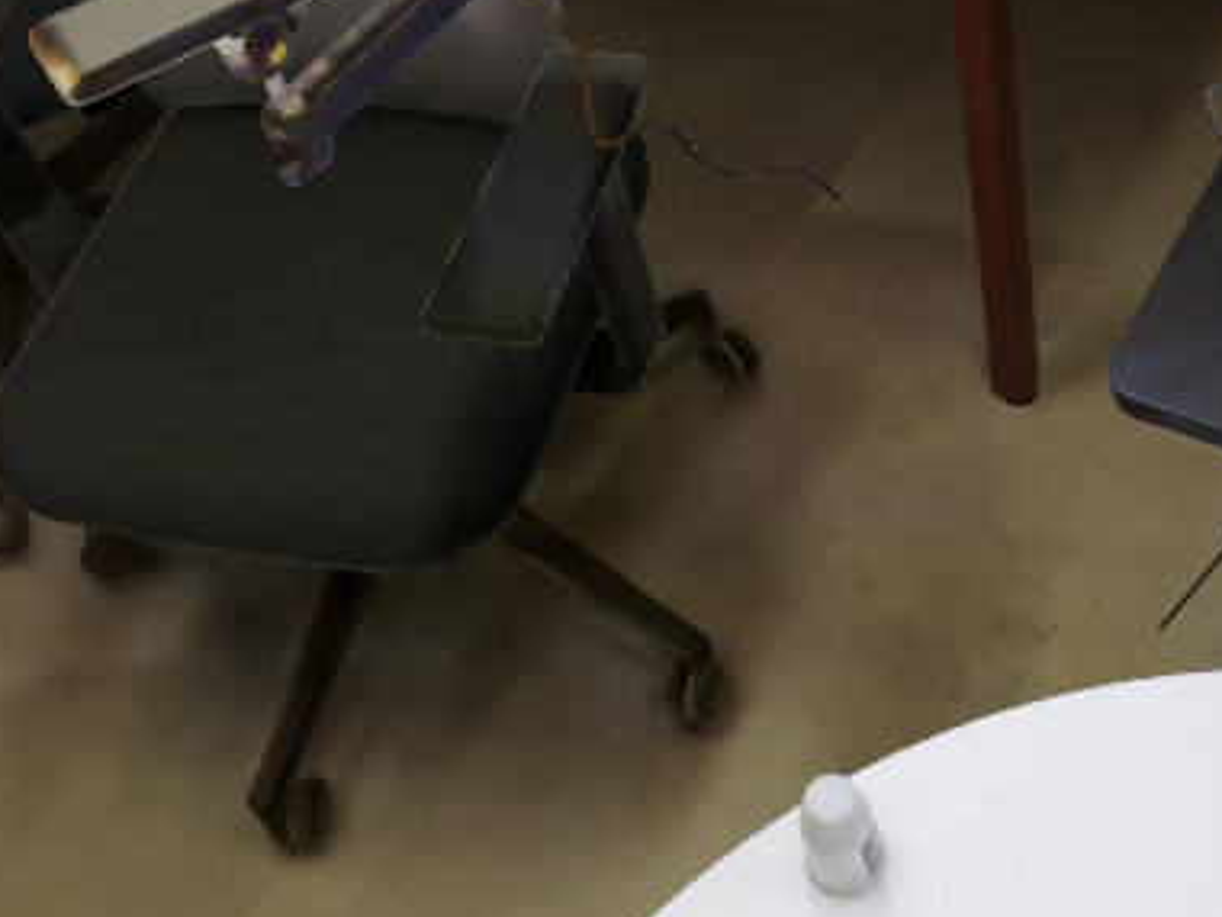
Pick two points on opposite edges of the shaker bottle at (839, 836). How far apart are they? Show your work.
True span ≈ 4.0 cm
Opposite edges: (804, 845), (879, 826)
Span in the image = sqrt((879 - 804)^2 + (845 - 826)^2) = 77 px
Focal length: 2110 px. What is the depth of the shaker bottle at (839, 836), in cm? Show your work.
Distance from the camera = focal length * true span / span in the image = 2110 * 4.0 / 77 = 109.6 cm
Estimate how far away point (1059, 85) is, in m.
2.53
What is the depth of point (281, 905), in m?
1.94
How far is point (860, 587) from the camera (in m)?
2.10
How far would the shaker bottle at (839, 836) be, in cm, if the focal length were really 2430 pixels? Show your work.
Distance from the camera = focal length * true span / span in the image = 2430 * 4.0 / 77 = 126.2 cm
